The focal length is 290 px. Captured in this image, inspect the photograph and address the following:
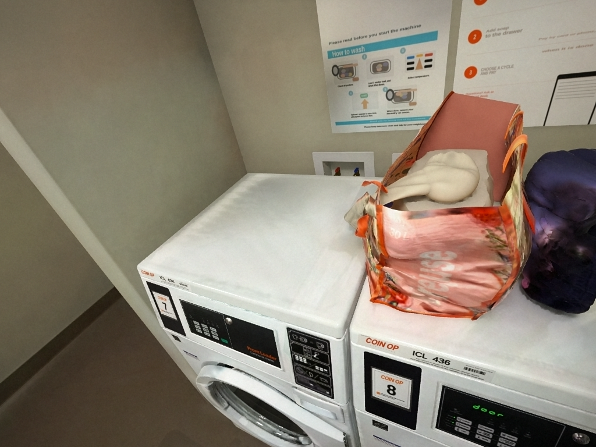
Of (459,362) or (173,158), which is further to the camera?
(173,158)

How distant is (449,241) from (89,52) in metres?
1.046

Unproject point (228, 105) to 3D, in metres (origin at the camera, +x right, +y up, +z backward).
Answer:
(-0.324, 0.552, -1.333)

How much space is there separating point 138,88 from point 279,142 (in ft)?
1.923

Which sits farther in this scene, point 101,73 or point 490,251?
point 101,73

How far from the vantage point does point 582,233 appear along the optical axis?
1.591 ft

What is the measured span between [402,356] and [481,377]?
0.412ft

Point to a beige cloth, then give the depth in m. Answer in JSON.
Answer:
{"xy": [460, 176], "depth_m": 0.517}

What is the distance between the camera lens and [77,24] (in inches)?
30.88

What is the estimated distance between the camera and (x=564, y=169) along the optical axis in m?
0.540

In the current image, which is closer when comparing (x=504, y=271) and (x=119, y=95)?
(x=504, y=271)

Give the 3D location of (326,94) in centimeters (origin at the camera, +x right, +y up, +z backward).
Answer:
(11.2, 50.0, -110.9)

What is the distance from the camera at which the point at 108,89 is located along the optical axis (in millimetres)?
872

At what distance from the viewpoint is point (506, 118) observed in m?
0.693

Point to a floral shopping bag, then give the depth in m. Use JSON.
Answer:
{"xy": [438, 258], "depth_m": 0.467}

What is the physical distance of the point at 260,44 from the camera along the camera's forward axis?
1.106 metres

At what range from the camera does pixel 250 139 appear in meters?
1.394

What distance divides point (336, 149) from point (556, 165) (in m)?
0.778

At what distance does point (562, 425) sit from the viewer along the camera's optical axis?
0.449 metres
